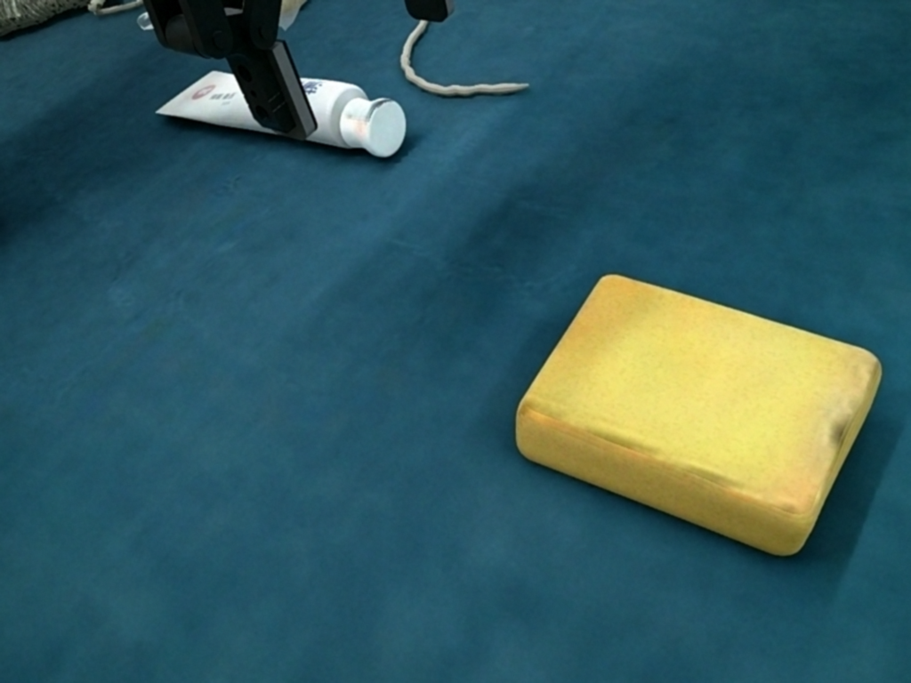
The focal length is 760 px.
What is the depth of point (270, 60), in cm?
26.6
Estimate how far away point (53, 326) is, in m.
0.38
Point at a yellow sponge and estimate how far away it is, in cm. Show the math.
Pixel: (665, 429)
Opposite edges: (554, 349), (843, 461)
Size in pixels = √((843 - 554)² + (461 - 349)²) = 310 px
True size ≈ 9.4 cm
Depth = focal length · true size / size in pixels = 760 · 9.4 / 310 = 23.0 cm
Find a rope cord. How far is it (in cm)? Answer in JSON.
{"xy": [409, 75], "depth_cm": 46.5}
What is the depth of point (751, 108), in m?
0.38
